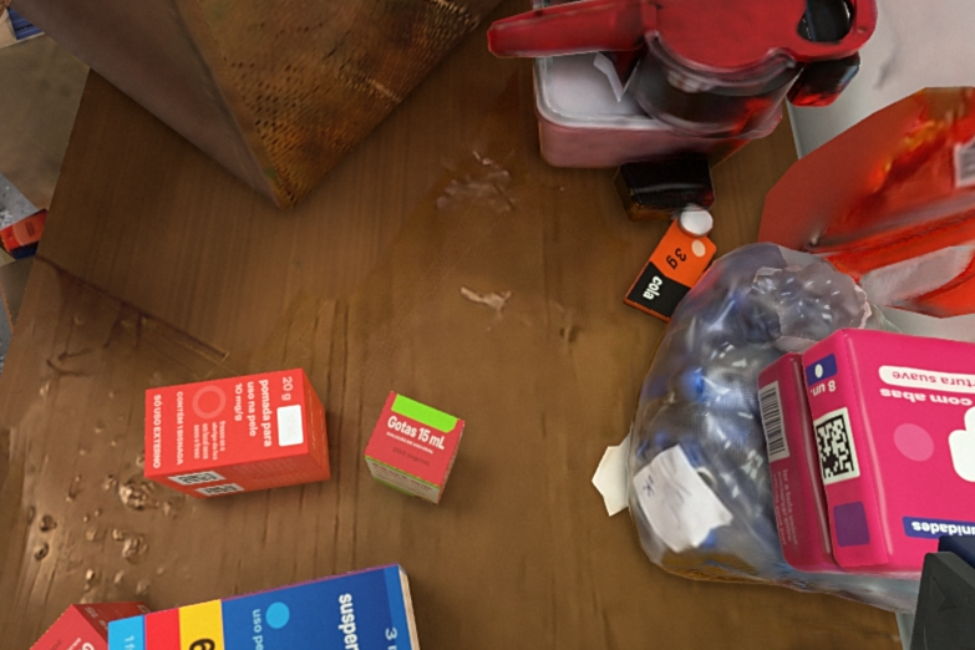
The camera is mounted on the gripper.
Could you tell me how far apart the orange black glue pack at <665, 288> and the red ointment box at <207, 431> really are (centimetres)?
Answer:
29.1
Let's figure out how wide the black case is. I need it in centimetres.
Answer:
4.0
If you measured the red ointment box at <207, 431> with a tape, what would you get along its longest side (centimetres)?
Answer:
8.1
